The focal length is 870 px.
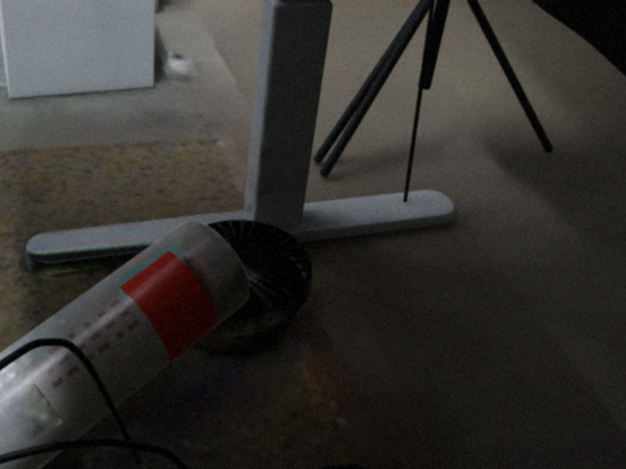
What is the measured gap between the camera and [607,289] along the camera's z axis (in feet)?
4.40

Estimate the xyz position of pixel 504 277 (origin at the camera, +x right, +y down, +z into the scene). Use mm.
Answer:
(292, 66, 1333)

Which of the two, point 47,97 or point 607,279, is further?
point 47,97

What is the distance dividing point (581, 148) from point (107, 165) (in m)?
0.90

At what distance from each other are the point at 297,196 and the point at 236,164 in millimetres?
248

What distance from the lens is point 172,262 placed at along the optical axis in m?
0.97

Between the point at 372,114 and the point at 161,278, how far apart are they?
0.84 meters

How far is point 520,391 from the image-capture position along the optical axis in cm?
114.3

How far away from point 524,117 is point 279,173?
724 millimetres

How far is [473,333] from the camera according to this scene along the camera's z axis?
1.22 metres

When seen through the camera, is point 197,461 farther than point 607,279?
No

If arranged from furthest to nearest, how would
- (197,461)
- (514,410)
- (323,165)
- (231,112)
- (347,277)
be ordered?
(231,112) → (323,165) → (347,277) → (514,410) → (197,461)

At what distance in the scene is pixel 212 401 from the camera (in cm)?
106.3

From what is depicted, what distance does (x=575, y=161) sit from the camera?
1649 millimetres

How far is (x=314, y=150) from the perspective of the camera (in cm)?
156.2

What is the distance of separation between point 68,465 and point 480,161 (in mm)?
948

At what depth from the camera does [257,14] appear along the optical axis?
201.8 cm

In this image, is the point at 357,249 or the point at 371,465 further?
the point at 357,249

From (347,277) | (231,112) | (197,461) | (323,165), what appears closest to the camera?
(197,461)

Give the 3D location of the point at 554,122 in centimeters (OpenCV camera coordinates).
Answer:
(48.8, -22.7, 176.6)

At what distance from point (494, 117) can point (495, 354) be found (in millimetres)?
694

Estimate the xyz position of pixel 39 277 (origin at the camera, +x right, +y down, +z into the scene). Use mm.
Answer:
(-378, 59, 1203)

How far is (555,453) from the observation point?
106.5cm
